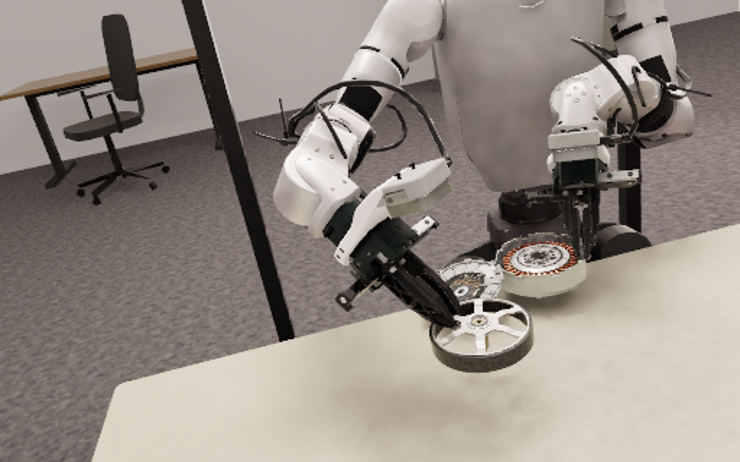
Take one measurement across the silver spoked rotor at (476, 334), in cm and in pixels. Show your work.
Actual size ≈ 8.5 cm
Opposite edges: (429, 334), (534, 334)
Size in the image = 534 − 429 = 105 px
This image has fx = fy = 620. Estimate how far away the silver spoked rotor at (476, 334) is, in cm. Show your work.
Depth = focal length × actual size ÷ size in the image = 620 × 8.5 ÷ 105 = 50.2 cm
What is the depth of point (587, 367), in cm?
54.6
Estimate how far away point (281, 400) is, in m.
0.582
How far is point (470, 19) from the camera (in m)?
0.756
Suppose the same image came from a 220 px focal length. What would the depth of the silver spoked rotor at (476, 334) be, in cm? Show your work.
Depth = focal length × actual size ÷ size in the image = 220 × 8.5 ÷ 105 = 17.8 cm
